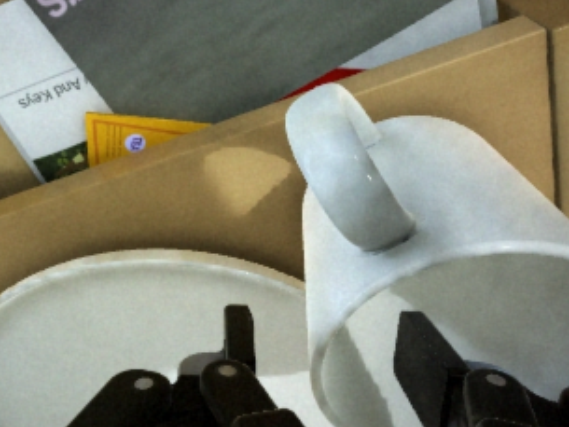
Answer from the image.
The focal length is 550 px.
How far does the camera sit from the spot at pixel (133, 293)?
10.3 inches

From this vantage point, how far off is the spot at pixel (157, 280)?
10.2 inches

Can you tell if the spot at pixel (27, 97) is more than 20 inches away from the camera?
no

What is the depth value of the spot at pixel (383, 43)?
9.6 inches

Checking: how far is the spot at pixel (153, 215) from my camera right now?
9.7 inches

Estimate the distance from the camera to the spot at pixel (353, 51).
9.5 inches

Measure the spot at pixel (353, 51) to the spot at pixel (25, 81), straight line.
5.8 inches

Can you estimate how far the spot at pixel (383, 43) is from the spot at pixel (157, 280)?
5.8 inches

